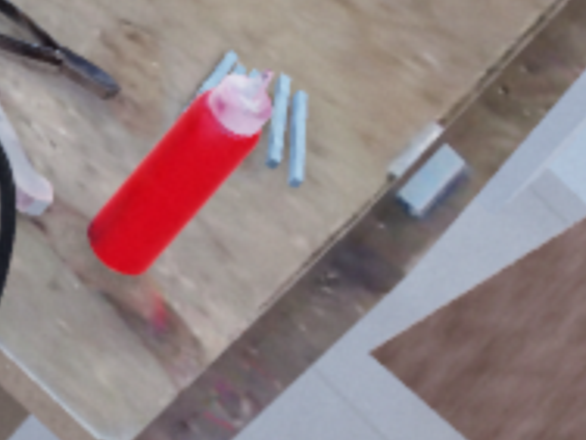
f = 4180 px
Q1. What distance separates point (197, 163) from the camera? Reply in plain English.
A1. It's roughly 3.10 m from the lens.

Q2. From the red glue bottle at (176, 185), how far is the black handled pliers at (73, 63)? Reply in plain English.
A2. ~0.22 m

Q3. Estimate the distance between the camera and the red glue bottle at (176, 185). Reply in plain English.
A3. The camera is 3.11 m from the red glue bottle at (176, 185).

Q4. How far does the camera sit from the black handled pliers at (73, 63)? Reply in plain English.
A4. Looks like 3.30 m.

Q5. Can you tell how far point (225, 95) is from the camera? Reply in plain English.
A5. That's 3.08 m.

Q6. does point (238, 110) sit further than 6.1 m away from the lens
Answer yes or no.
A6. no

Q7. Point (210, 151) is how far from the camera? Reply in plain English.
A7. Its depth is about 3.09 m.

